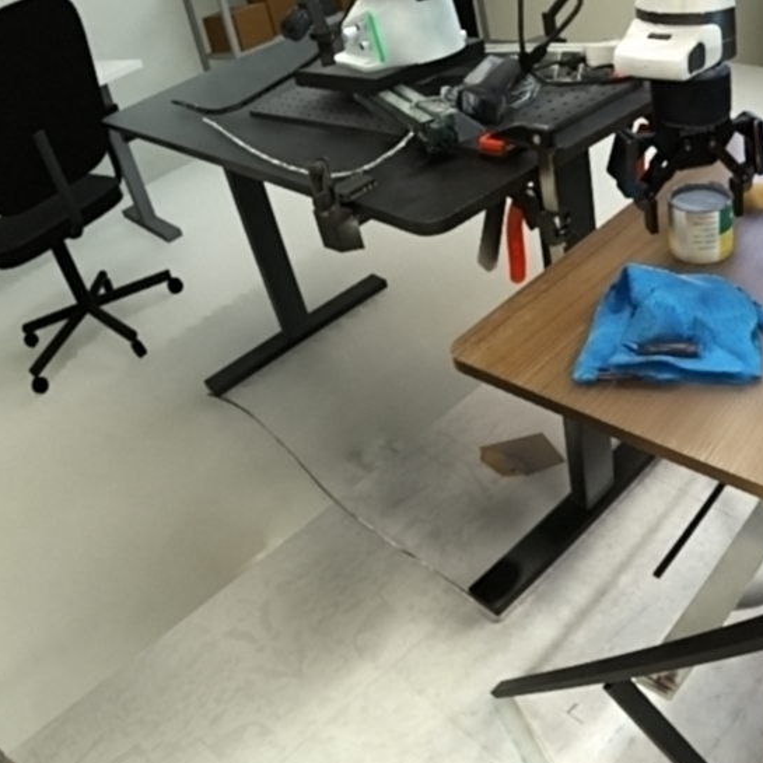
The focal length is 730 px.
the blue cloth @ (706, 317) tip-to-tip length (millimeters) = 141
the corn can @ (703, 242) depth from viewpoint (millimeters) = 667
